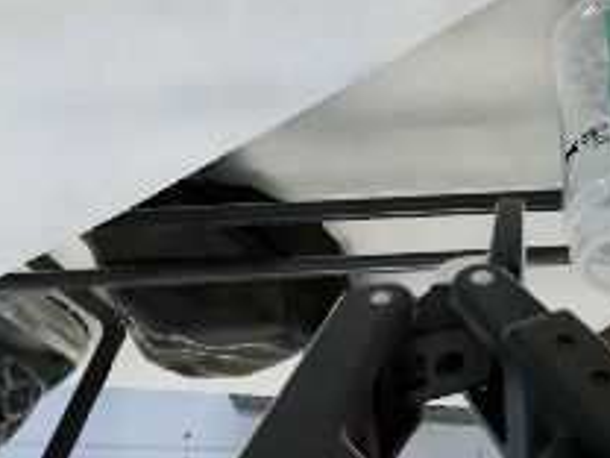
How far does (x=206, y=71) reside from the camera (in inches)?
9.10

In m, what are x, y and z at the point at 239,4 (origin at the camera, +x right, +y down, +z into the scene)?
(-0.018, -0.074, 0.211)

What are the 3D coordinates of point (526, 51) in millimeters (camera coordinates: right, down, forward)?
(85, -69, 215)

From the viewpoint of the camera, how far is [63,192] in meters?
0.265

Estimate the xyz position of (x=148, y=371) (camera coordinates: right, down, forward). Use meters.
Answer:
(-0.101, 0.105, 0.567)

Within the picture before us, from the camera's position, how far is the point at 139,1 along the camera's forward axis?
22.3 cm

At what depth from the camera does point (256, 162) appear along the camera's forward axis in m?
0.313

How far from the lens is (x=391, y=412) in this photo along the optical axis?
0.120m

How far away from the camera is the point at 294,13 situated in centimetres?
20.6

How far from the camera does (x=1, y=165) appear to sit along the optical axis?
0.273 m

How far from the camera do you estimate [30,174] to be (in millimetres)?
269

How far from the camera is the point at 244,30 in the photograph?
21.6 cm
